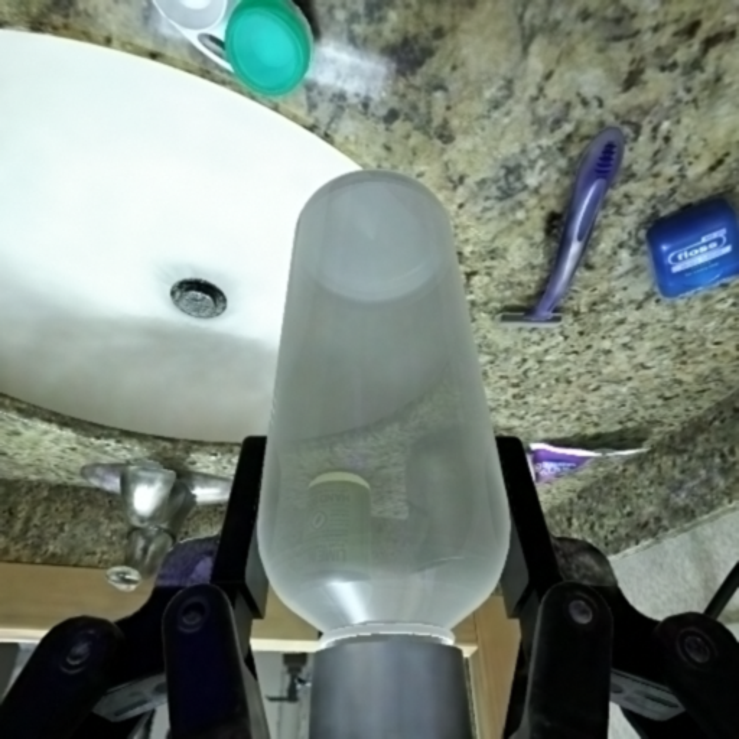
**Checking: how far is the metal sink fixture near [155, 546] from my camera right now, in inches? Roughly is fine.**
17 inches

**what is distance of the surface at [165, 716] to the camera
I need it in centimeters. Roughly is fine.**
44 centimeters

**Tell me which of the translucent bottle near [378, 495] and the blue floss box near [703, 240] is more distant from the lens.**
the blue floss box

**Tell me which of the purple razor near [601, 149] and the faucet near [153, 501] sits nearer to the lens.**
the purple razor

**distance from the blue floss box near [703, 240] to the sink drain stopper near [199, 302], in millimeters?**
438 millimeters

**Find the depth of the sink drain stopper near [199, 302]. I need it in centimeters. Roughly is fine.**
51 centimeters

